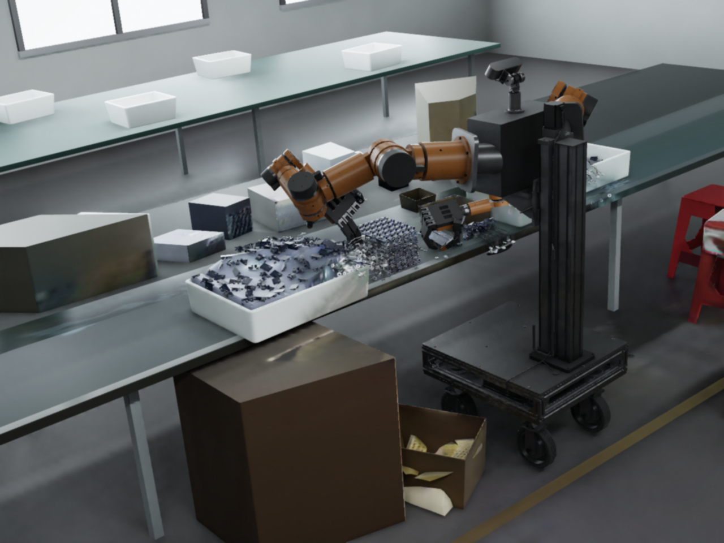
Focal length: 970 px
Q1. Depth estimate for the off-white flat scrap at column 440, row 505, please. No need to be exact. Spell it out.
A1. eleven feet

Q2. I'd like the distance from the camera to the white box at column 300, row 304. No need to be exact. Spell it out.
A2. eleven feet

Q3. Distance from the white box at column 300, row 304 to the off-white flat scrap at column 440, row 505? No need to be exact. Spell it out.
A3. three feet

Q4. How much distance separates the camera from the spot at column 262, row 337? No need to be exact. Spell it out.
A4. eleven feet

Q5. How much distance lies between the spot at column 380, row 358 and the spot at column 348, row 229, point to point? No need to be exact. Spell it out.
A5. two feet

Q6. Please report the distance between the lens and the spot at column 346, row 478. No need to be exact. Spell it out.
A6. eleven feet

